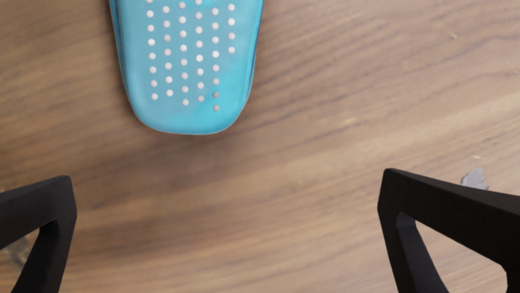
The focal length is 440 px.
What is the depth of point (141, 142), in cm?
20.8
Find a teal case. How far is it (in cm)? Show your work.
Pixel: (181, 28)
Opposite edges: (113, 25), (258, 33)
Span in pixels = sqrt((258 - 113)^2 + (33 - 25)^2) = 145 px
Actual span ≈ 6.0 cm
Depth = focal length * actual span / span in pixels = 440 * 6.0 / 145 = 18.2 cm
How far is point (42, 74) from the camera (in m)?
0.197
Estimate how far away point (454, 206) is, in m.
0.077
